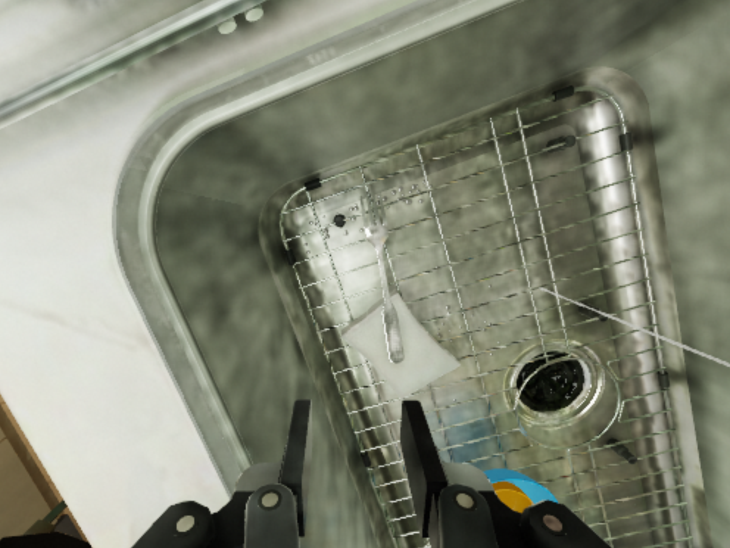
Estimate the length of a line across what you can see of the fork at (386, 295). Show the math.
Actual size ≈ 14.3 cm
Endpoints: (375, 225), (398, 363)
Apparent size = sqrt((398 - 375)^2 + (363 - 225)^2) = 140 px
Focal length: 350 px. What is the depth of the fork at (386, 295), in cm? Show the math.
Distance = focal length * actual size / apparent size = 350 * 14.3 / 140 = 35.8 cm
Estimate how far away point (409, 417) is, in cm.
11.8
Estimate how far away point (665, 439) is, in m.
0.425
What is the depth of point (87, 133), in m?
0.145
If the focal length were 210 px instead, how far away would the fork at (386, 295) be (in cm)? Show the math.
Distance = focal length * actual size / apparent size = 210 * 14.3 / 140 = 21.4 cm
